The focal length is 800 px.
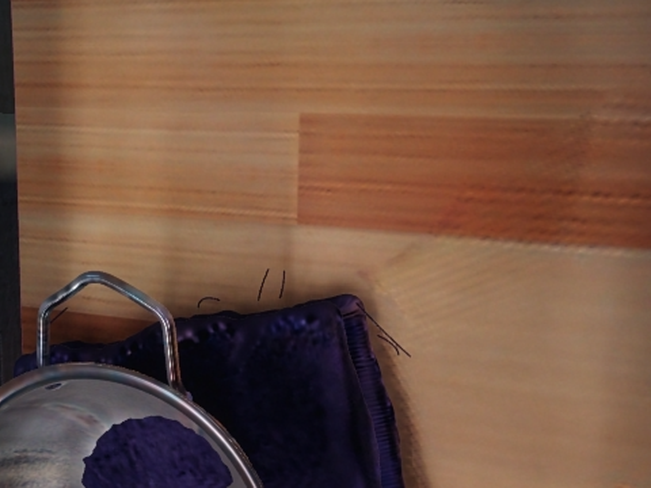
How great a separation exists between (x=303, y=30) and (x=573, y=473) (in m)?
0.128

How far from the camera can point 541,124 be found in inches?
7.38

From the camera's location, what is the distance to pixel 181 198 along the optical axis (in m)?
0.218

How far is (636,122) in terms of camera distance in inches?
7.14

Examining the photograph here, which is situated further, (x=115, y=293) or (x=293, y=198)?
(x=115, y=293)

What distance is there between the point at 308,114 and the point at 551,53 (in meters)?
0.060

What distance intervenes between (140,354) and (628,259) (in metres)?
0.125

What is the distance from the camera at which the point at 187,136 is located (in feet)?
0.706

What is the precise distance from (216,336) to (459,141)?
0.257ft

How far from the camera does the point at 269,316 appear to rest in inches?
7.93

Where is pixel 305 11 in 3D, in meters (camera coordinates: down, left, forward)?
(-0.058, 0.005, 0.201)

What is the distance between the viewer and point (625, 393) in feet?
0.624

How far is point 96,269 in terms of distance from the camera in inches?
9.04

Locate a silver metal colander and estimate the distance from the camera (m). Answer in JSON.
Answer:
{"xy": [12, 429], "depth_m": 0.207}

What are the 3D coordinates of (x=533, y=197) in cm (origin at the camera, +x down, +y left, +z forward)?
(-1.1, -4.9, 19.0)

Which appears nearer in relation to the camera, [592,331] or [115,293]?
[592,331]

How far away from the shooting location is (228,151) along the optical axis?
21.2cm
